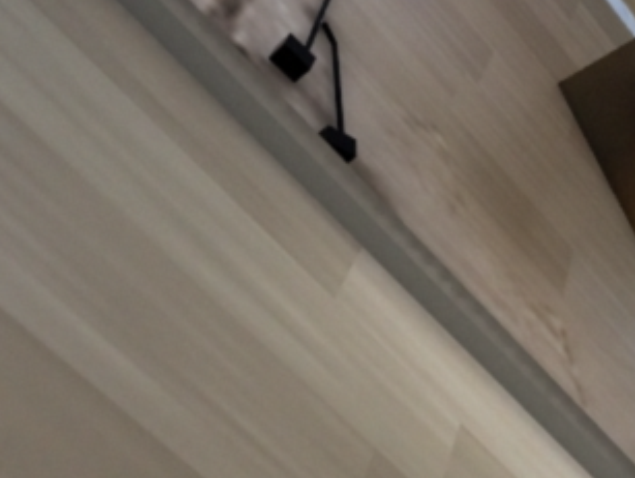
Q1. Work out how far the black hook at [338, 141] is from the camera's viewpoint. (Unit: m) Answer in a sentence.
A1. The black hook at [338, 141] is at a depth of 0.534 metres.

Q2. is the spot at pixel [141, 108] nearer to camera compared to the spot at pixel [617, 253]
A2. Yes.

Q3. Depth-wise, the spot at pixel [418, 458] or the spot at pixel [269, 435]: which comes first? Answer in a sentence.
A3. For the spot at pixel [418, 458] versus the spot at pixel [269, 435], closer to the camera is the spot at pixel [269, 435].

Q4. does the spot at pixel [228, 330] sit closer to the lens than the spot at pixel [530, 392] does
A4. Yes.

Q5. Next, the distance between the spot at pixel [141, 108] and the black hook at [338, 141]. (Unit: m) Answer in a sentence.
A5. distance from the spot at pixel [141, 108] to the black hook at [338, 141] is roughly 0.142 metres

